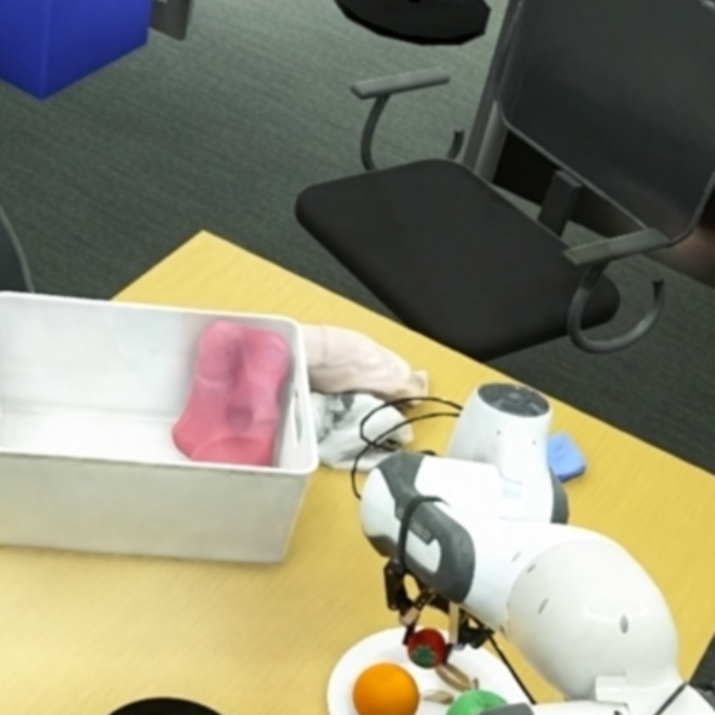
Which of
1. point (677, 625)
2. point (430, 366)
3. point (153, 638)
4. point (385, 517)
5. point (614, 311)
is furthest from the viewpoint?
point (614, 311)

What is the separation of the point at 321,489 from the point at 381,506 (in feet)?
1.80

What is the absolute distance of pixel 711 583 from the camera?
1.87 meters

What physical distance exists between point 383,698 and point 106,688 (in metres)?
0.29

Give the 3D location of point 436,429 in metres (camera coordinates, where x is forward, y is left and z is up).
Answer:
(2.000, -0.105, -0.096)

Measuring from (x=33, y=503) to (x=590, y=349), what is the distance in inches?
57.38

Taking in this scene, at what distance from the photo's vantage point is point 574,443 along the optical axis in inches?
80.09

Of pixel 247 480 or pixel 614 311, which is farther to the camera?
pixel 614 311

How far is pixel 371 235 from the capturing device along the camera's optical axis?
2.93 meters

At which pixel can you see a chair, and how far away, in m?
(603,47), 3.036 m

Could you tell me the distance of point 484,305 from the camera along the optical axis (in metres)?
2.81

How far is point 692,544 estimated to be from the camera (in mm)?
1920

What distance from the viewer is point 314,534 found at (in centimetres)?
179.4

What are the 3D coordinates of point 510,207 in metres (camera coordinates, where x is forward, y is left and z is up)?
(3.118, -0.309, 0.303)

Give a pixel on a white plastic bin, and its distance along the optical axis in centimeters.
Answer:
(103, 378), 185.7 centimeters

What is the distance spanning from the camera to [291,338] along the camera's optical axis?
185.5 cm

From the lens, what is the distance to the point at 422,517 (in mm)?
1232

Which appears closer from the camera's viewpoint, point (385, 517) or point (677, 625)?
point (385, 517)

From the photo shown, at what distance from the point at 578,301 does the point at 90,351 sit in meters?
1.16
